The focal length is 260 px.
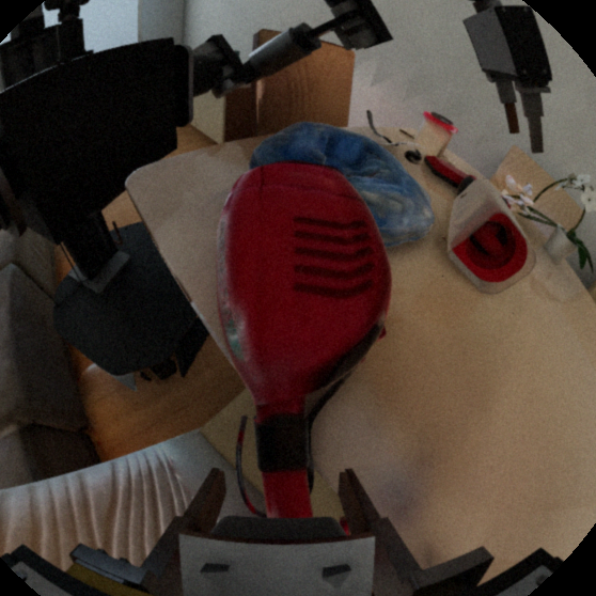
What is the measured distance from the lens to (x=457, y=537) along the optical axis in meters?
0.140

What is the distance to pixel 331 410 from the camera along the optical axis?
0.198m

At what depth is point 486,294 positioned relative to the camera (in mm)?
321

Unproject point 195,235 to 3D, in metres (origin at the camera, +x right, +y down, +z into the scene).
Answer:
(-0.113, -0.070, 0.273)

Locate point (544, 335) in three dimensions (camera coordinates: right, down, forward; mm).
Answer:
(421, 62, 309)

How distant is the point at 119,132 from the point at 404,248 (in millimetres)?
476

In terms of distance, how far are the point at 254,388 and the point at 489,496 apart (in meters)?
0.270

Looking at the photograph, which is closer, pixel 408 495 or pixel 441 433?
pixel 408 495

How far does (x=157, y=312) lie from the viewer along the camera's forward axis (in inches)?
26.42

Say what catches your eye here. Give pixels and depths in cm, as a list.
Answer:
- potted white orchid (564,248): 44.7 cm

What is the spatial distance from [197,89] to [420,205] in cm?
53.9

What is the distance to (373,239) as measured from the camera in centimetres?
16.3

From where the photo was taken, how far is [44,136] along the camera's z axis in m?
0.175

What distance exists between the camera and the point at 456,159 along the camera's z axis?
675 mm

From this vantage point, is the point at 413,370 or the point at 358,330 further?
the point at 413,370

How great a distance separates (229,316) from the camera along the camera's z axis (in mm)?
143

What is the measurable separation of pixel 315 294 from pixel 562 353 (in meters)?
0.507

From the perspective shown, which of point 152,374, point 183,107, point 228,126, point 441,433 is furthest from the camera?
point 228,126
